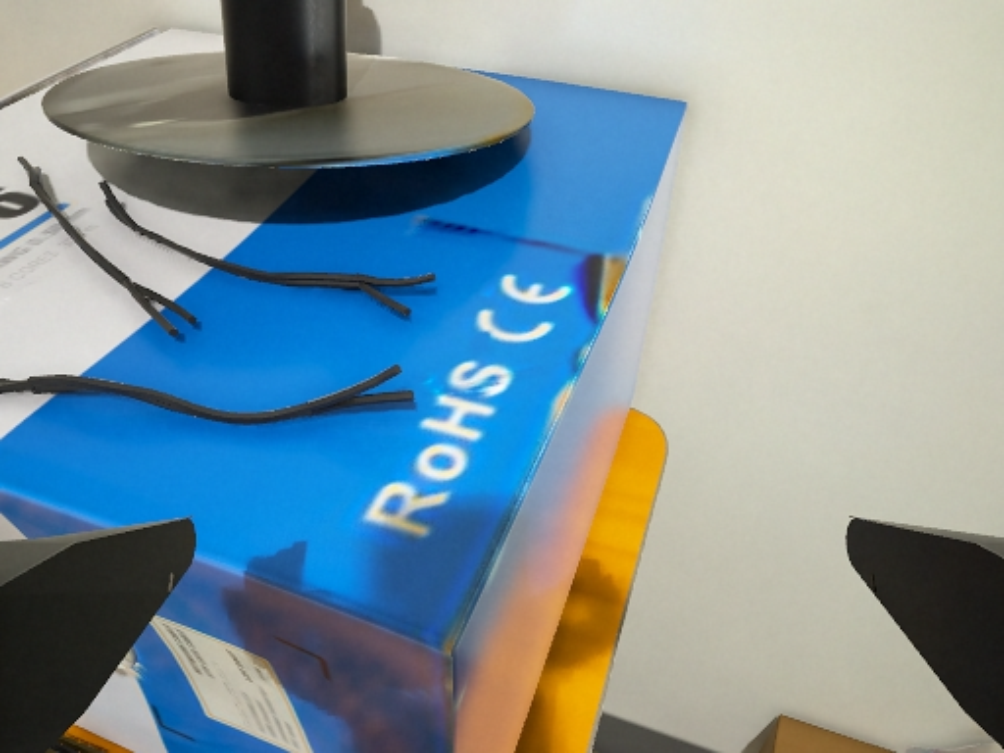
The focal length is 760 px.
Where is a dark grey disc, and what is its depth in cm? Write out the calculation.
Position in the image: (230, 95)
Edges: (57, 84), (505, 84)
Size in the image = 505 - 57 = 448 px
Real size ≈ 23.1 cm
Distance from the camera = focal length · real size / size in the image = 760 · 23.1 / 448 = 39.2 cm
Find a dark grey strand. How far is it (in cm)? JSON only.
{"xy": [183, 312], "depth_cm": 28.9}
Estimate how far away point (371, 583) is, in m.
0.210
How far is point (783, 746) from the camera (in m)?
0.821
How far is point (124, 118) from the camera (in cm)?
32.9
